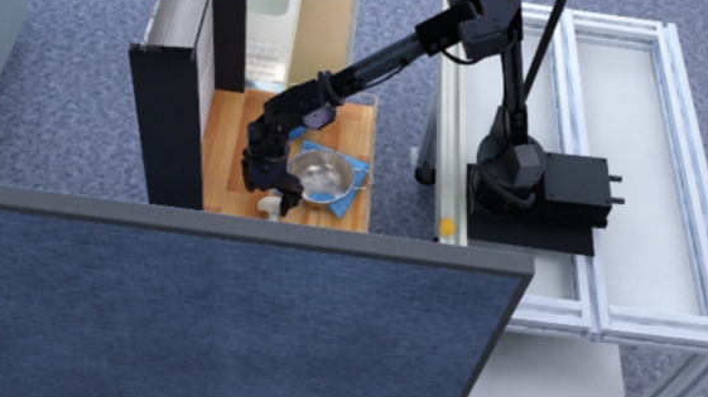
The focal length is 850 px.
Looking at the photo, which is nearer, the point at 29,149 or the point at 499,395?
the point at 499,395

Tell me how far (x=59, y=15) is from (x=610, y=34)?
1.345 meters

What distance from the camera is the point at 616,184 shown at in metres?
1.368

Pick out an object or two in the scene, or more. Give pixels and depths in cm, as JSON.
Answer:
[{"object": "silver wok", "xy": [333, 166], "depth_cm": 125.1}]

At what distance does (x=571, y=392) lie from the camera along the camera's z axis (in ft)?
4.815

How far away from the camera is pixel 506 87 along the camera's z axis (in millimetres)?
1061

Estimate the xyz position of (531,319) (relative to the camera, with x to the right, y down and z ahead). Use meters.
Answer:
(0.242, 0.164, 1.153)

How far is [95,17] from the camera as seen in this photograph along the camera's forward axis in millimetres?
2151

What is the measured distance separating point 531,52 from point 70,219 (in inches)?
37.27

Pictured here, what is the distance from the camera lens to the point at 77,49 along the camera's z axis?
2.078m

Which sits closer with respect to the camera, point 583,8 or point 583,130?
point 583,130

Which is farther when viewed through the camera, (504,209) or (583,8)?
(583,8)

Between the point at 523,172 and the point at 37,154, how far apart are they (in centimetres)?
118.6

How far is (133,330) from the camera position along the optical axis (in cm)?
104.4

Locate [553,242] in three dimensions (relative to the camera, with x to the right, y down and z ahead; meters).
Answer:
(0.289, 0.064, 1.232)

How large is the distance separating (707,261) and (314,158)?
596 millimetres

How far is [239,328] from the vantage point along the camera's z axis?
1.017m

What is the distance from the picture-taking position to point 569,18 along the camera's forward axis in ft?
5.046
